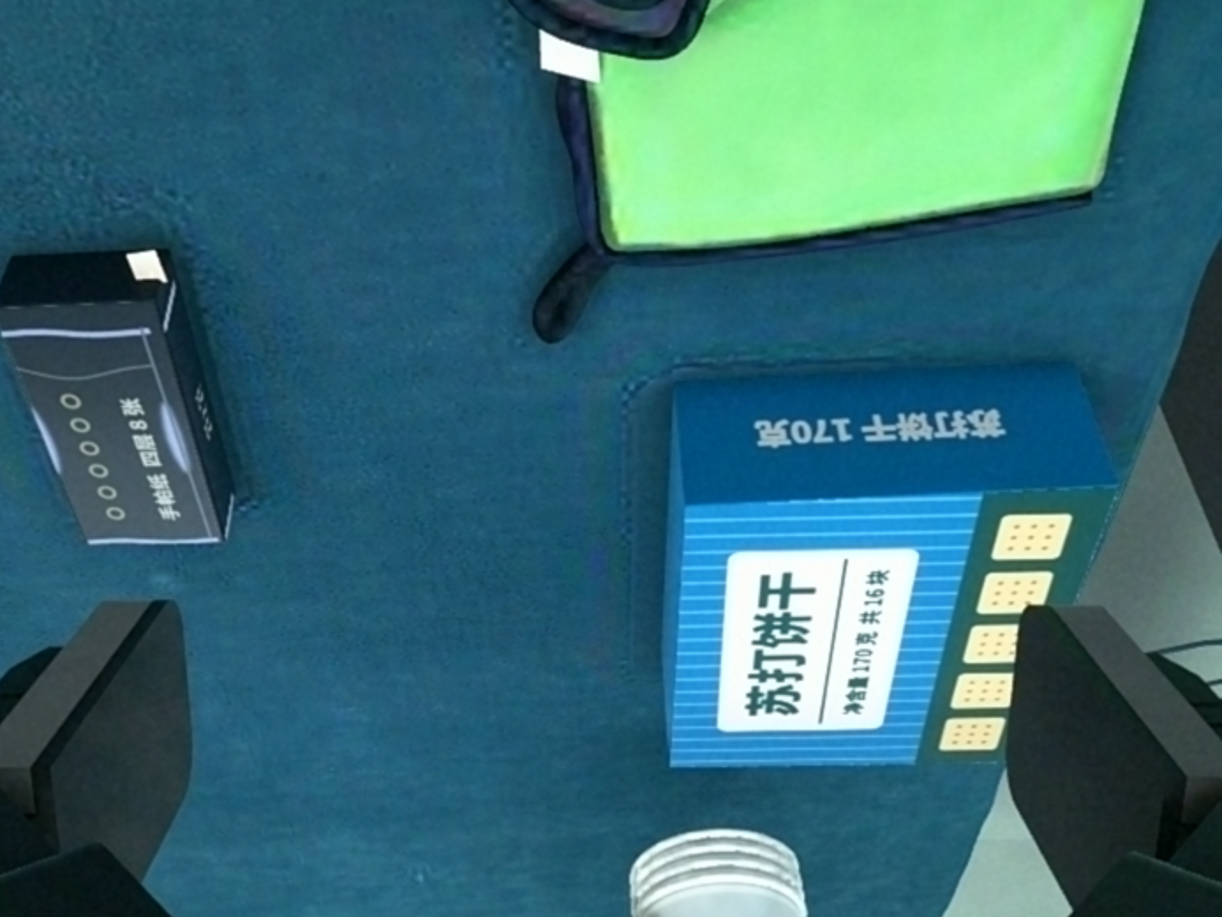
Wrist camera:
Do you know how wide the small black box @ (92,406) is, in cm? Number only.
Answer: 5.6
